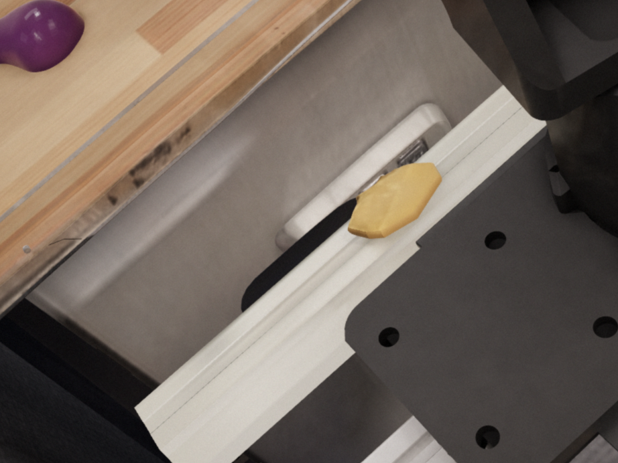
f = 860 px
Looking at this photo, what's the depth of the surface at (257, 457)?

0.582 metres

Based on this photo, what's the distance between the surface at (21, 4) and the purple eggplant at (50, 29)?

0.069 metres

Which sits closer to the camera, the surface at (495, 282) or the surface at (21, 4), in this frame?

the surface at (495, 282)

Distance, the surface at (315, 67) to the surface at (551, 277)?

0.227 metres

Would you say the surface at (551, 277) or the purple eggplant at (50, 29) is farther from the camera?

the purple eggplant at (50, 29)

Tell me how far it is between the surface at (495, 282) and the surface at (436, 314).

0.018 metres

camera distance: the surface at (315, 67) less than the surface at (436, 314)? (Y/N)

N

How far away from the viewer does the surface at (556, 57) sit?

0.167 metres

